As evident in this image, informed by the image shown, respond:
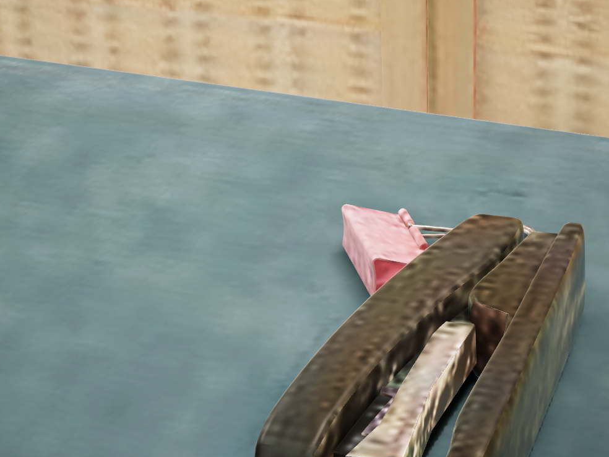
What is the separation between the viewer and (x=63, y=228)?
608 millimetres

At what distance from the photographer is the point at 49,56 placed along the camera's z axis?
1.329 metres

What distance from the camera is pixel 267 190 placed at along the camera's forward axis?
0.622 metres

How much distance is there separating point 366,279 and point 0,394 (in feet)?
0.350

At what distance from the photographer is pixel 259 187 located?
0.623 meters

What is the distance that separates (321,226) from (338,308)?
1.81 inches

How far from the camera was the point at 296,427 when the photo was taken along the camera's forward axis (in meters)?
0.470

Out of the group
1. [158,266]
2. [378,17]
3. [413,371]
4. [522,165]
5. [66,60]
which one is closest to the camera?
[413,371]

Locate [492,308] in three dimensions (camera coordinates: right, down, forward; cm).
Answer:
(4.7, 2.0, 50.9)

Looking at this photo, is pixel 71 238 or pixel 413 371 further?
pixel 71 238

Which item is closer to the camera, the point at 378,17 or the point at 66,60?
the point at 378,17

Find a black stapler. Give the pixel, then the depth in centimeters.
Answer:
[513, 301], 51.1 centimeters

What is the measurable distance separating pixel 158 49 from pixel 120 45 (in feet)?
0.087

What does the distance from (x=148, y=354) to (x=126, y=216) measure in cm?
7.7

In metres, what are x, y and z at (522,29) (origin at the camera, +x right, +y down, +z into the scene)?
(0.129, -0.118, 1.203)

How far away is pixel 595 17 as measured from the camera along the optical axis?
1.180 m

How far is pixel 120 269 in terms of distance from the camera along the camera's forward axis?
585 millimetres

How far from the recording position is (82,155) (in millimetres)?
648
